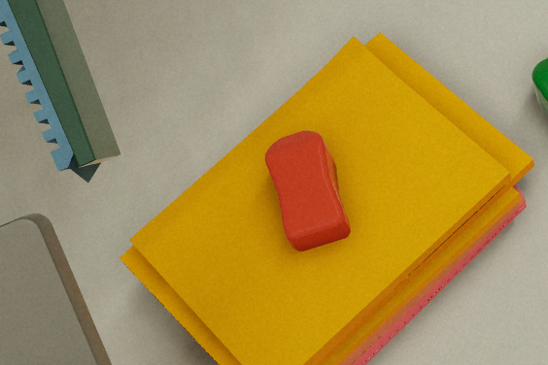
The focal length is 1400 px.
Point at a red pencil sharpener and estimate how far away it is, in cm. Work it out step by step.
Position in the image: (304, 228)
Edge pixels: (292, 134), (323, 245)
Span in the image = sqrt((323 - 292)**2 + (245 - 134)**2) = 115 px
Actual span ~ 3.7 cm
Distance from the camera = focal length * actual span / span in the image = 1400 * 3.7 / 115 = 45.0 cm
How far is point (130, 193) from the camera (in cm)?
50.4
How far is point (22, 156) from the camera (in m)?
0.523
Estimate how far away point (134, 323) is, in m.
0.478
